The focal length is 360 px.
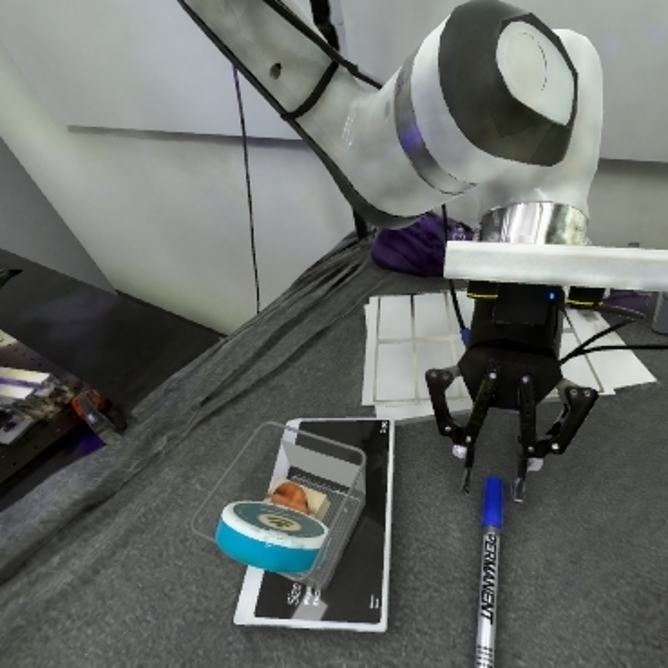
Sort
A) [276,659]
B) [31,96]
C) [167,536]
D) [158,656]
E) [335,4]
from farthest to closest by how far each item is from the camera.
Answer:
[31,96] > [335,4] > [167,536] > [158,656] > [276,659]

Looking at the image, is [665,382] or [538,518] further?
[665,382]

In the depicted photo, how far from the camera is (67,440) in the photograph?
0.466 meters

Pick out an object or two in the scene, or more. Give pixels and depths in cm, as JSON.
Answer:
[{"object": "clear container", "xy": [297, 466], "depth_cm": 32.9}]

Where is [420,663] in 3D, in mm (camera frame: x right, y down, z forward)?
(64, 243, 220)

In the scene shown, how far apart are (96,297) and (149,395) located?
1.110 feet

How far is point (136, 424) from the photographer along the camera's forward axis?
1.474ft

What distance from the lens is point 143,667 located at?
0.865 ft

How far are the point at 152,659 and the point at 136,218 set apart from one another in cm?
145.7

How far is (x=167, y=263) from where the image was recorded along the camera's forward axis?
1.557 m

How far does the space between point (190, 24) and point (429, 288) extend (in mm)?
654

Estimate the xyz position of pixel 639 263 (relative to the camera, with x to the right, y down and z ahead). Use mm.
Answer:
(171, -35, 188)

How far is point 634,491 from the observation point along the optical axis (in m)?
0.274

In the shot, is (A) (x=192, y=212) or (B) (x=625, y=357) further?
(A) (x=192, y=212)

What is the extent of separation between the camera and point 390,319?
20.62 inches

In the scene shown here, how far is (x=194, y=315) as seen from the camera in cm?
173.5

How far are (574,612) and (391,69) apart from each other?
27.54 inches

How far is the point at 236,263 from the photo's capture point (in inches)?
49.02
